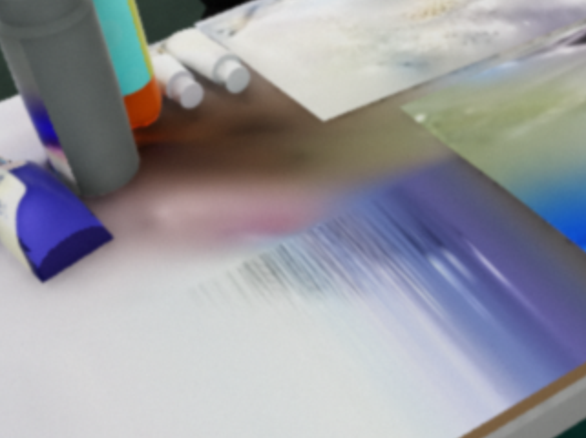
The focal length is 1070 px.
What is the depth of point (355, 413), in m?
0.75
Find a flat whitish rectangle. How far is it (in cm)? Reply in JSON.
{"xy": [334, 22], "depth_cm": 106.6}
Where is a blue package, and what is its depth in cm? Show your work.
Position in the image: (13, 194)
Edge pixels: (7, 249), (69, 188)
Span in pixels = √((69 − 7)² + (249 − 188)²) = 87 px
Actual span ≈ 7.1 cm
Depth = focal length × actual span ÷ span in pixels = 1070 × 7.1 ÷ 87 = 87.3 cm
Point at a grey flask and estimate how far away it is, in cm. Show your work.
Position in the image: (73, 70)
Edge pixels: (18, 91), (111, 55)
Span in pixels = √((111 − 18)² + (91 − 55)²) = 100 px
Actual span ≈ 7.9 cm
Depth = focal length × actual span ÷ span in pixels = 1070 × 7.9 ÷ 100 = 84.5 cm
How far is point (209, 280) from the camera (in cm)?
85.3
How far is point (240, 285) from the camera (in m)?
0.85
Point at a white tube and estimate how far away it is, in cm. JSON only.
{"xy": [225, 75], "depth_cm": 101.7}
